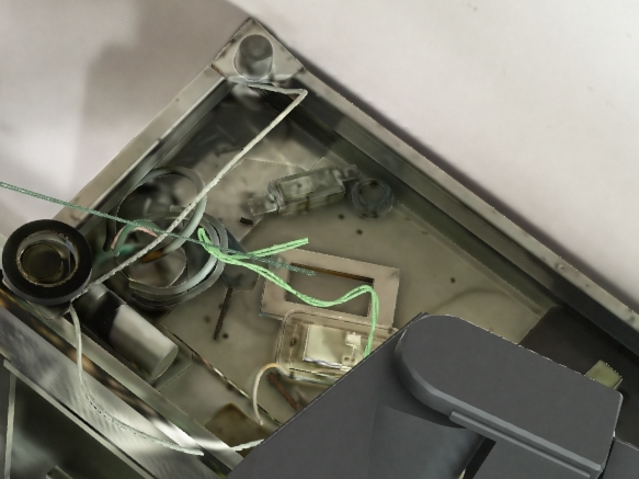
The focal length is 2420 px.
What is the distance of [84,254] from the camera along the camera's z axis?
6.489 ft

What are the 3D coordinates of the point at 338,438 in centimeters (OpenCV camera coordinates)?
(1.3, 13.7, 166.2)

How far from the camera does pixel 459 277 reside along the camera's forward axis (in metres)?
2.126

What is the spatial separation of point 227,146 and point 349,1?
0.207 metres

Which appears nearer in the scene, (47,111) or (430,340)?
(430,340)

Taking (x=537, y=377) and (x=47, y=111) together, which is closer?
(x=537, y=377)

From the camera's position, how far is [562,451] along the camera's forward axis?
1.697 meters

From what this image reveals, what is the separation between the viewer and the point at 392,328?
6.808 feet

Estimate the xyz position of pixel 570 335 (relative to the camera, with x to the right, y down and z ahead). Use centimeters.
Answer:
(21.8, 8.4, 210.2)

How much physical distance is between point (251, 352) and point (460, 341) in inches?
14.56

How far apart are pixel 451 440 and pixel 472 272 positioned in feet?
1.420

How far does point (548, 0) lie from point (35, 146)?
0.916 m

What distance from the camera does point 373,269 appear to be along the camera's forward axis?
6.918 ft

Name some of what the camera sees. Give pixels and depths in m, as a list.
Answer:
- green twisted wires (326, 304): 1.895 m
- cords (225, 170): 1.970 m
- dark grey wheel (368, 201): 2.141 m
- silver capacitor (113, 318): 2.031 m
- black tape roll (69, 289): 1.961 m

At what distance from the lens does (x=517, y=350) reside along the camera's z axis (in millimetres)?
1744

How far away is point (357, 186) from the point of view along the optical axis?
2.149m

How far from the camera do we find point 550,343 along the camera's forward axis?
82.50 inches

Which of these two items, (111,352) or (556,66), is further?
(111,352)
